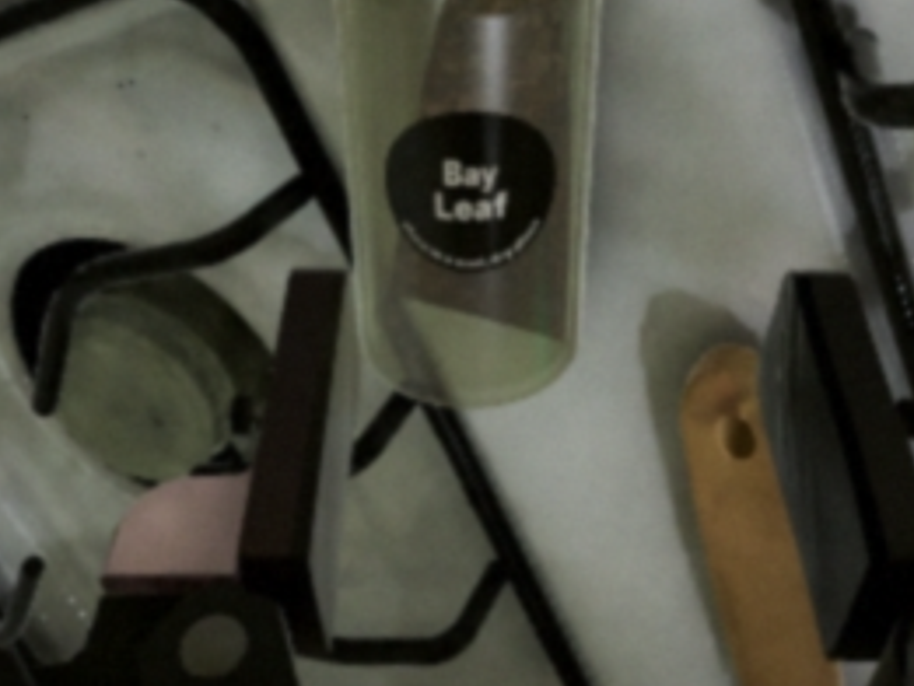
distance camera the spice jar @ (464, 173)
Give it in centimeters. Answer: about 16.4cm
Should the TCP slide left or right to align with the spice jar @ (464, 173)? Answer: left
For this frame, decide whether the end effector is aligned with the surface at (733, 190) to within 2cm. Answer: no
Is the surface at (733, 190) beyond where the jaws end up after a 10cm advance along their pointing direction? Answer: no
